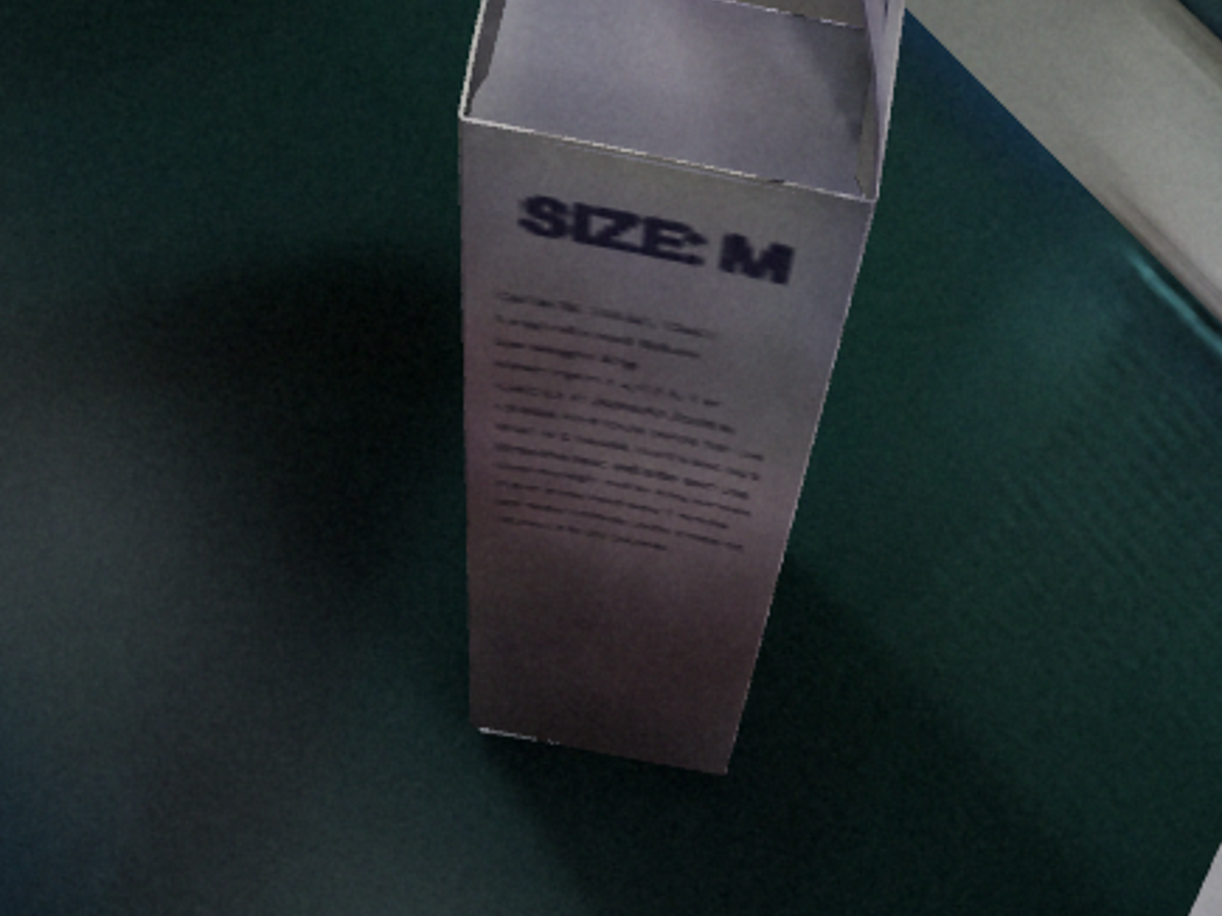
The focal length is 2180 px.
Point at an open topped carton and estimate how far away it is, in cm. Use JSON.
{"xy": [686, 369], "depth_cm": 26.5}
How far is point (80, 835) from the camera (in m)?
0.355
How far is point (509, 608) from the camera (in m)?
0.331
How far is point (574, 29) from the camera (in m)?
0.221
